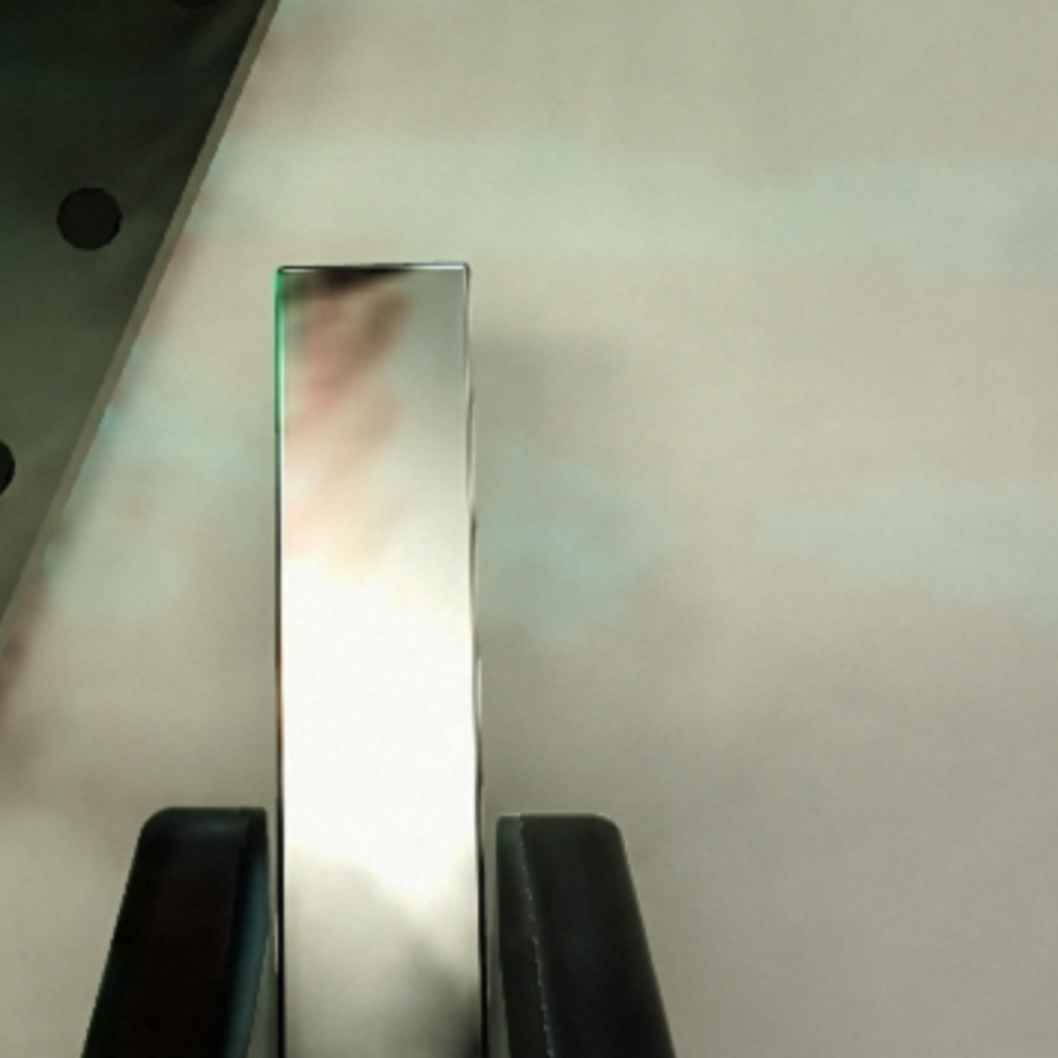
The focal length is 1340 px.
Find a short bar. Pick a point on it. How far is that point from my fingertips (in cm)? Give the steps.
Where the fingertips would meet: at (385, 936), depth ≈ 8.3 cm
Short bar: at (407, 596), depth ≈ 8.3 cm
Ahead = object depth - fingertip depth = 8.3 - 8.3 = 0.0 cm
Right of the fingertips ≈ 0.1 cm
Down from the fingertips ≈ -2.1 cm
Straight-line distance = sqrt(ahead^2 + right^2 + down^2) = sqrt(0.0^2 + 0.1^2 + (-2.1)^2) = 2.1 cm
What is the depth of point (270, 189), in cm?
13.3
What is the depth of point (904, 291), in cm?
13.1
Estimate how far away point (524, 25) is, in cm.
13.4
